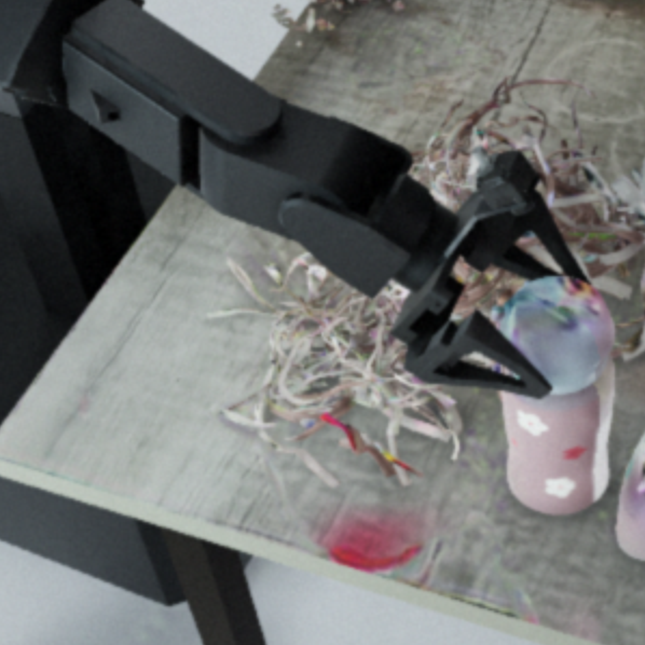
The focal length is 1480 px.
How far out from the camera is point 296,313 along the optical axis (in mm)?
1172

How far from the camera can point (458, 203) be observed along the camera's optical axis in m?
1.05

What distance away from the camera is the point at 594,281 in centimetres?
115.4

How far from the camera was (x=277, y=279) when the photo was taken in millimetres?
1206

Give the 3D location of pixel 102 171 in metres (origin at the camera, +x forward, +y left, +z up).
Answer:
(1.861, 0.269, 0.185)

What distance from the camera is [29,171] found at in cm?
176.0

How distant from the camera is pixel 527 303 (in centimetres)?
93.0

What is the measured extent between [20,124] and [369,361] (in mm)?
752

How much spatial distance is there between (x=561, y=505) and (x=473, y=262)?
0.21 m

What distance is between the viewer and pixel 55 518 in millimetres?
1861

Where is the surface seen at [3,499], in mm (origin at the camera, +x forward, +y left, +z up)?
(1893, 400, -223)

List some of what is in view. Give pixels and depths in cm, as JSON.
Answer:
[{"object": "drinking bottle", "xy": [549, 436], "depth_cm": 96.5}]

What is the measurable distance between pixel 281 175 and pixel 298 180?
1.1cm

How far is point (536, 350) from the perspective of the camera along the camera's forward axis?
91.4 centimetres

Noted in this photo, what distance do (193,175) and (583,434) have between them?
304 mm
